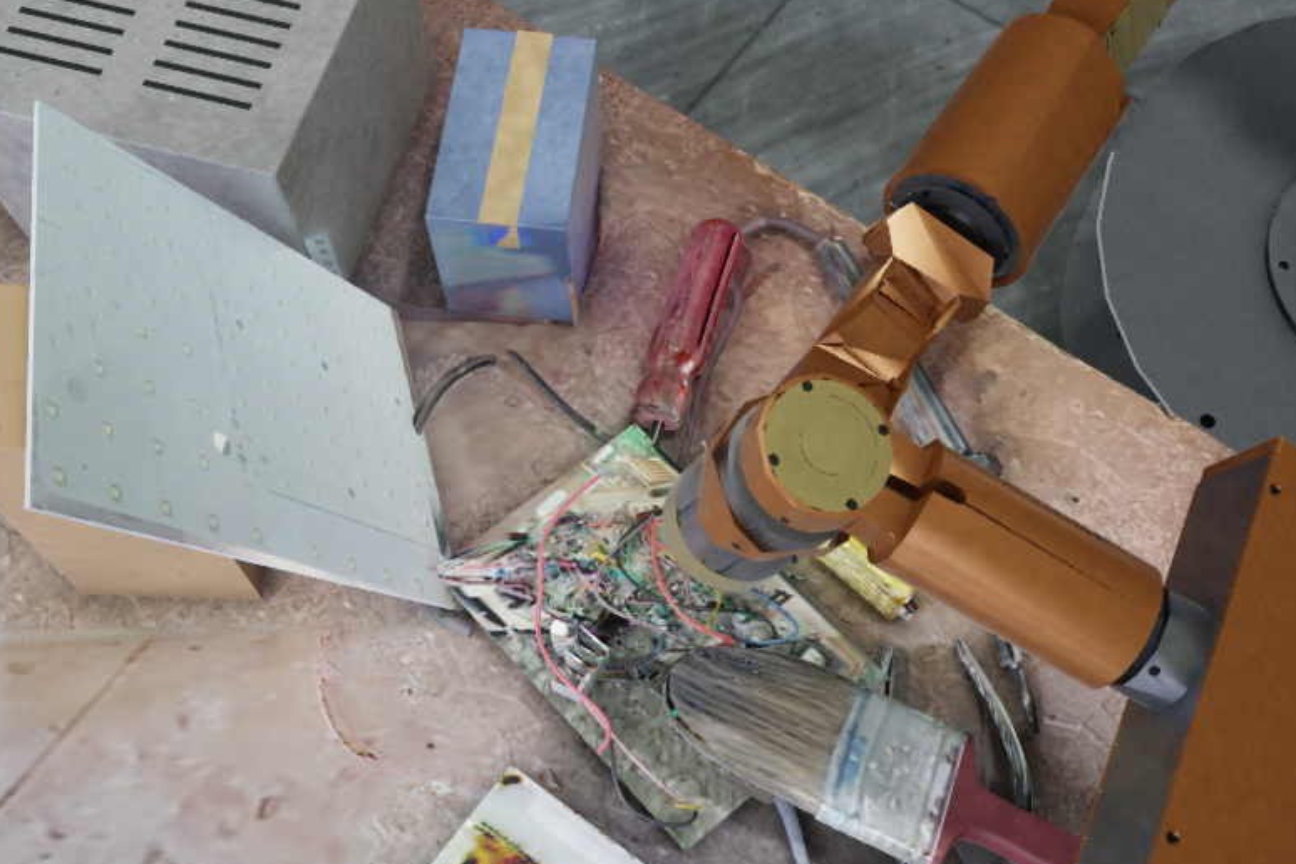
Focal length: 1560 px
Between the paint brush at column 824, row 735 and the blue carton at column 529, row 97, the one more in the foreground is the paint brush.
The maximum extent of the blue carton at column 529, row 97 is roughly 5.3 inches.
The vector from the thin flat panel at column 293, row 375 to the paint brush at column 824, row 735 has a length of 10.2 inches.
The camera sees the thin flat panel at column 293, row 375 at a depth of 25.1 inches.
